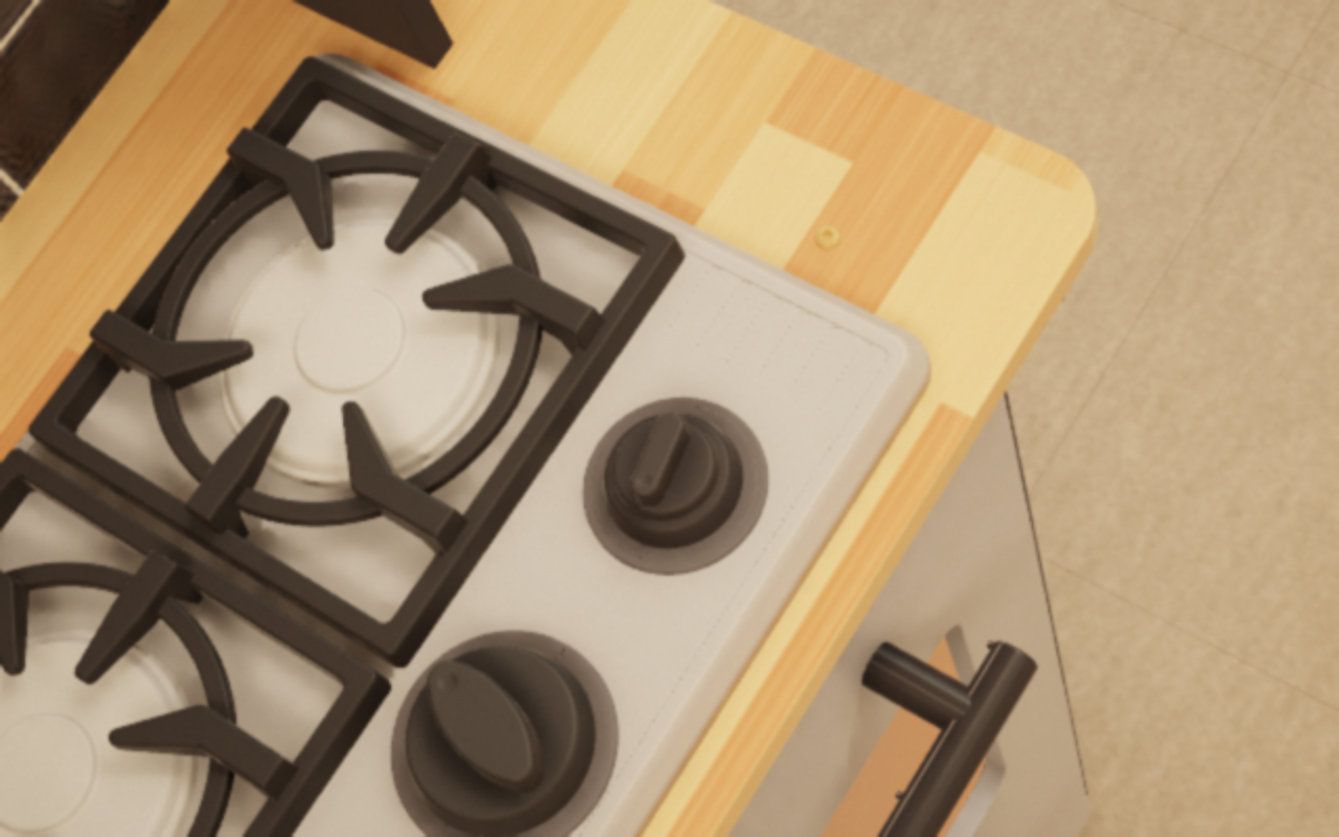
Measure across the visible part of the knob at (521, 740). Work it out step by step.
True span ≈ 4.6 cm
Opposite edges: (405, 740), (593, 740)
Span in pixels = 593 − 405 = 188 px
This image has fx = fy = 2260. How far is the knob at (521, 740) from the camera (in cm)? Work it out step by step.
Depth = focal length × true span ÷ span in pixels = 2260 × 4.6 ÷ 188 = 55.3 cm
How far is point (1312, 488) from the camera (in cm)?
110.7
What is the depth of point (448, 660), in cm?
55.2
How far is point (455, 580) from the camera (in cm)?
57.8
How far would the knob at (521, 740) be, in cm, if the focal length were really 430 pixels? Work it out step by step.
Depth = focal length × true span ÷ span in pixels = 430 × 4.6 ÷ 188 = 10.5 cm
